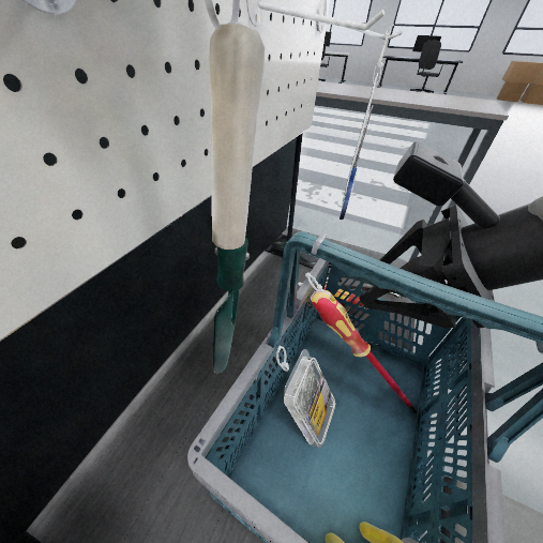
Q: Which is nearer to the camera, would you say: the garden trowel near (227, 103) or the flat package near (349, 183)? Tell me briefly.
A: The garden trowel, it seems.
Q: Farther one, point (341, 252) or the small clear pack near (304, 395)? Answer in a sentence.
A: The small clear pack near (304, 395) is further.
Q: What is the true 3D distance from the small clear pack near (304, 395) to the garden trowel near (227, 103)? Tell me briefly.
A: Estimated: 287 millimeters.
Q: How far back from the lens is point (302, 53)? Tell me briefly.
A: Close to 322 millimeters.
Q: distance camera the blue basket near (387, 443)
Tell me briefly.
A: 335 millimeters from the camera.
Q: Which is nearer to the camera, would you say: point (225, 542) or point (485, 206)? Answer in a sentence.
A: Point (485, 206) is the nearer one.
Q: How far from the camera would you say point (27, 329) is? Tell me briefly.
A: Somewhere near 193 millimeters.
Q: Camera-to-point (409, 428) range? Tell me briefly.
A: Somewhere near 349 millimeters.
